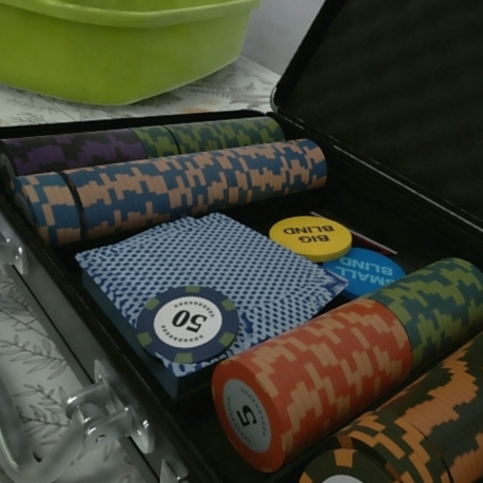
Give your best guess for how wide the round chip at pixel column 182, row 316 is.
(1) 2.4cm
(2) 3.9cm
Answer: 2
please estimate depth for the blue playing cards at pixel column 225, row 255
(1) 35.3cm
(2) 24.8cm
(3) 50.2cm
(4) 17.4cm
Answer: 2
Can you tell how far the round chip at pixel column 182, row 316 is from the camera?
(1) 9.3cm
(2) 20.2cm
(3) 43.9cm
(4) 95.6cm
Answer: 2
Compute the norm of the vector from the round chip at pixel column 182, row 316 to the blue playing cards at pixel column 225, row 255.
(1) 5.3cm
(2) 8.1cm
Answer: 1
